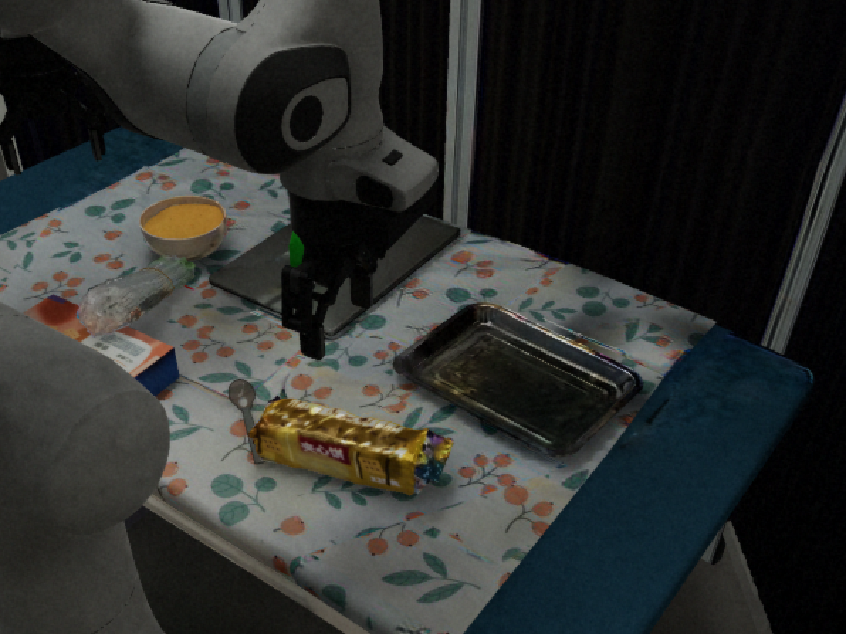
(1) What's the overall length of the yellow biscuit package at column 422, row 461? I need it in cm. A rough figure will do.
Solution: 20 cm.
(2) Ignore everything else; how wide is the yellow biscuit package at column 422, row 461? I need it in cm. A rough figure will do.
Solution: 7 cm.
(3) What's the range from the camera to the bowl at column 180, row 247? I need it in cm. A rough figure will do.
Solution: 129 cm.
